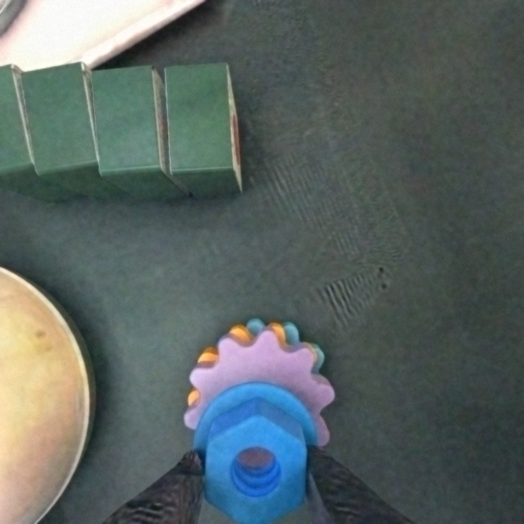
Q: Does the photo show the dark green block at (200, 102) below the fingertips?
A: No.
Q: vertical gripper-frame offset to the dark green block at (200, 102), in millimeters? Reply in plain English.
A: Roughly 100 mm up.
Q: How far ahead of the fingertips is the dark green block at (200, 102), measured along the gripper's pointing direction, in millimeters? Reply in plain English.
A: That'd be 40 mm.
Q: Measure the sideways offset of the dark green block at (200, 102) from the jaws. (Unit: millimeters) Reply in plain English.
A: Looks like 18 mm left.
